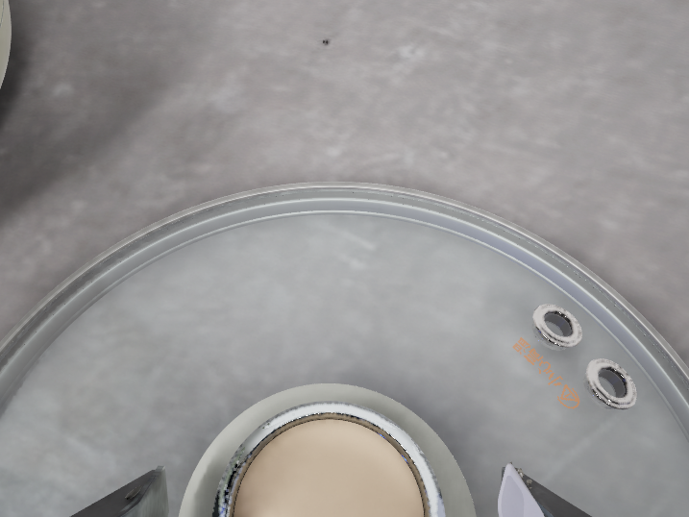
Point (575, 28) — depth?
Answer: It's about 11.0 inches away.
Between point (313, 137) and point (177, 216), which is nearer the lens?
Answer: Point (177, 216).
So how far away from us is point (322, 92) in this picture?
Answer: Looks like 10.0 inches.
